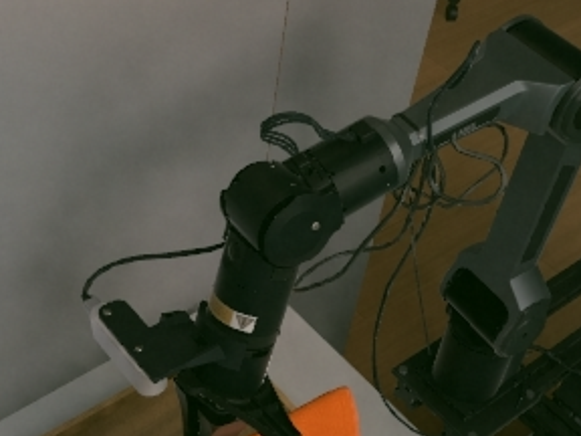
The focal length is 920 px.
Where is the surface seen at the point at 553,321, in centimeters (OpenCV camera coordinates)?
(61.4, 24.4, 220.5)

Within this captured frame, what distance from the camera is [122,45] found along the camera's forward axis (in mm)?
802

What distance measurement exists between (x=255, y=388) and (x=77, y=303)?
349mm

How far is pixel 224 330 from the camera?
0.664 metres

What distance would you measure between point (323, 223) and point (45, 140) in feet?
0.983

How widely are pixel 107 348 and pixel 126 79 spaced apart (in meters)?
0.274

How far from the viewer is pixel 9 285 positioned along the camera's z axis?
87.8 centimetres

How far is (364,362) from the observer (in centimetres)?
205.0

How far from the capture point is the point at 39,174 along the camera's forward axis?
82.0 cm

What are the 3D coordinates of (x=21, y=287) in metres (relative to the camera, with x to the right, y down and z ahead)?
(-0.266, 0.069, 0.893)

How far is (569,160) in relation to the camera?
0.801 meters

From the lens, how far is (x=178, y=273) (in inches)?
42.86

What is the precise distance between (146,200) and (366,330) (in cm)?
123.3

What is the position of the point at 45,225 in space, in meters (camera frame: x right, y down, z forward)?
(-0.234, 0.007, 0.866)

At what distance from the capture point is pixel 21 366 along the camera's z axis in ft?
3.180

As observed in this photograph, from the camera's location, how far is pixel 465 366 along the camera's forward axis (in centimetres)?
96.4
